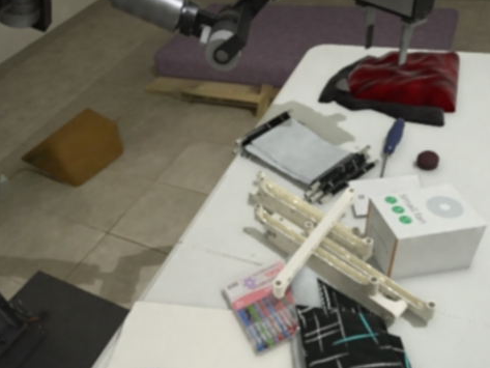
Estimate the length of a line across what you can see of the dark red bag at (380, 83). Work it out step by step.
Real span ≈ 32.0 cm
Endpoints: (328, 79), (457, 90)
Span in the image = √((457 - 328)² + (90 - 79)²) = 129 px
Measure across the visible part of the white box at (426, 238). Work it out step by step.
Real span ≈ 14.3 cm
Endpoints: (418, 188), (432, 273)
Span in the image = √((432 - 418)² + (273 - 188)²) = 86 px
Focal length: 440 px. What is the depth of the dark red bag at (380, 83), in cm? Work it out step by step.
Distance from the camera = focal length · real span / span in the image = 440 · 32.0 / 129 = 109.1 cm
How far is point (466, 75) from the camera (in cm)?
114.0
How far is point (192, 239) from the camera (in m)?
0.869
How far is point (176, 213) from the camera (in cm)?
208.5
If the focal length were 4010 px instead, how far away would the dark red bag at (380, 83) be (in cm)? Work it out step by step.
Distance from the camera = focal length · real span / span in the image = 4010 · 32.0 / 129 = 994.7 cm
